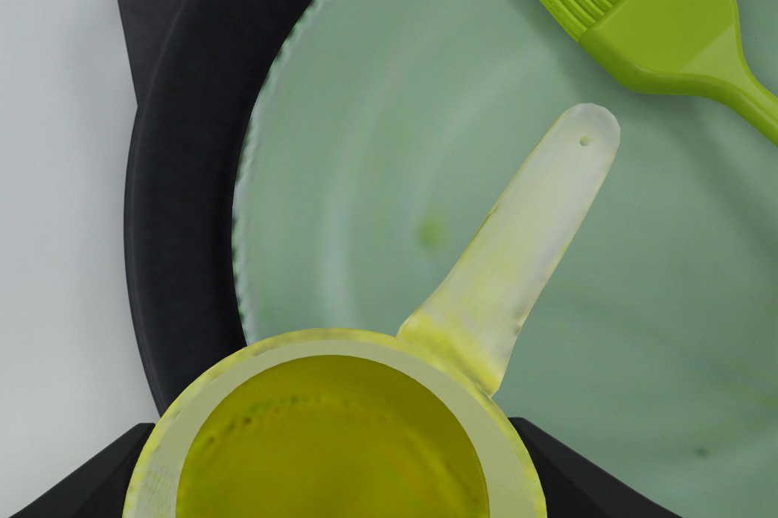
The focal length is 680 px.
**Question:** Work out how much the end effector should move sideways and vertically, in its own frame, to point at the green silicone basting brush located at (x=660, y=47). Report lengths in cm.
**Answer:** Aligning the claw with the green silicone basting brush located at (x=660, y=47) in gripper coordinates takes 8 cm right and 5 cm up.

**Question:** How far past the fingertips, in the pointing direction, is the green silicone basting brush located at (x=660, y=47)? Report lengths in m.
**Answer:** Moving straight along its axis, the tool tip reaches the level of the green silicone basting brush located at (x=660, y=47) after 0.07 m.

